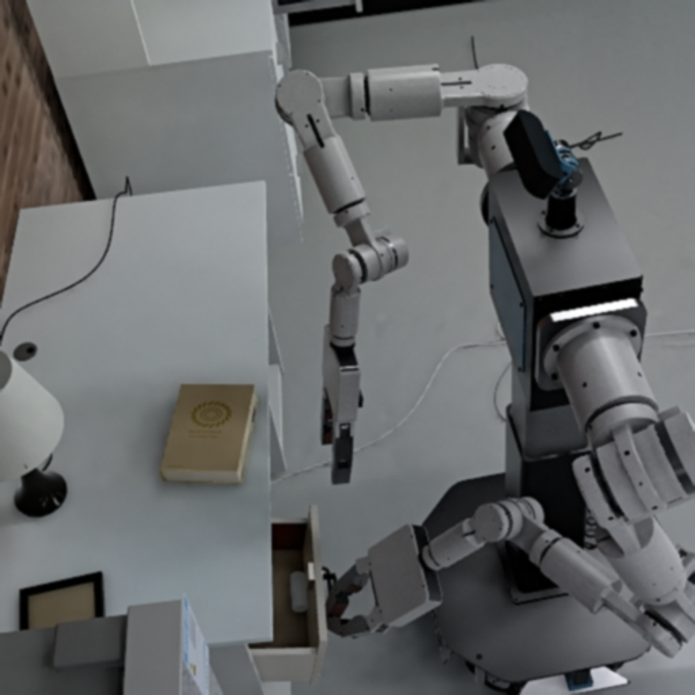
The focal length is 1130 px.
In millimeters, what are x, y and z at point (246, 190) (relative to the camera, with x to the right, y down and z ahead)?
(-248, -384, 2760)

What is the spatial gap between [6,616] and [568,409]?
1.089 metres

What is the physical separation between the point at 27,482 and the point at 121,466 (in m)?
0.188

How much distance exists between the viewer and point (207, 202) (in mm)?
2746

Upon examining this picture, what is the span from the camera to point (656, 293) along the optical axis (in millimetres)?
3376

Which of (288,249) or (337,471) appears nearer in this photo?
(337,471)

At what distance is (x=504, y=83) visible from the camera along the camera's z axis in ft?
6.655

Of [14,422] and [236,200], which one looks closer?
[14,422]

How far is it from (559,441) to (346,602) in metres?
0.519

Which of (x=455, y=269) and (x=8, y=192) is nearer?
(x=8, y=192)

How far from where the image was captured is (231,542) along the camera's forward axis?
2111mm

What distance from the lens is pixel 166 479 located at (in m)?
2.216

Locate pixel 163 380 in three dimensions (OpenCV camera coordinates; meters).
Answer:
(-0.390, 0.071, 2.388)

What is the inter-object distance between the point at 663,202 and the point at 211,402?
6.411 ft

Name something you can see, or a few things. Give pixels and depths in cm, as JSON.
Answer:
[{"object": "tan hardcover book", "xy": [208, 413], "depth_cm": 226.2}]

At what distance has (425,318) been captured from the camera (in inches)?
134.16

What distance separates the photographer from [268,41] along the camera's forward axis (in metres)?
3.143

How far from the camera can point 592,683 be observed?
2.458 meters
